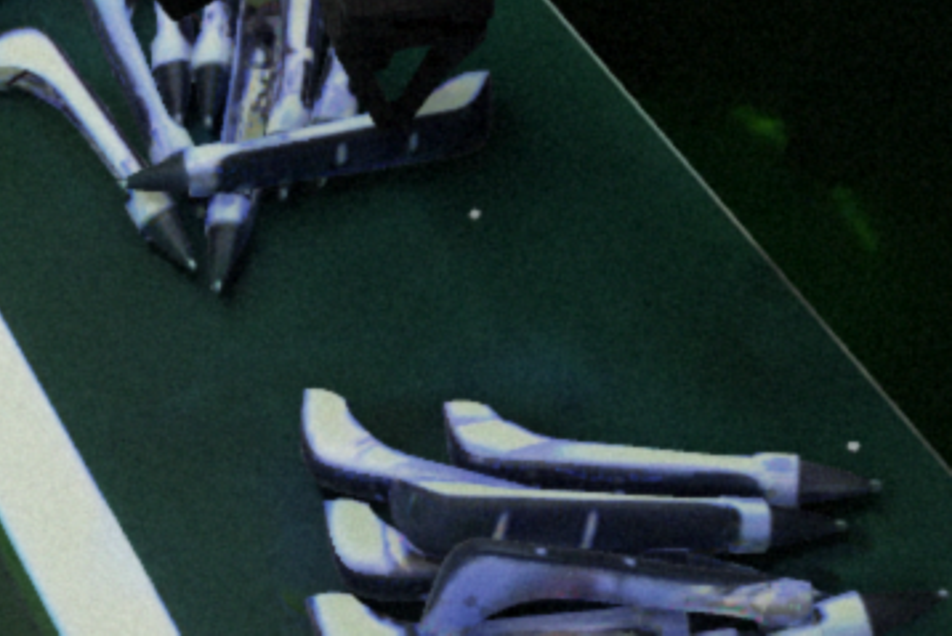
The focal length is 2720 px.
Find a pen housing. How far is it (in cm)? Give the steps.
Position in the image: (456, 115)
Edges: (176, 191), (491, 106)
Apparent size = √((491 − 176)² + (191 − 106)²) = 326 px
Physical size ≈ 14.9 cm
Distance from the camera = focal length × physical size ÷ apparent size = 2720 × 14.9 ÷ 326 = 124.3 cm
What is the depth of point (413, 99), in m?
1.21
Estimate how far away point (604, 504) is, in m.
1.08
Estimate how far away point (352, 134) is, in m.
1.23
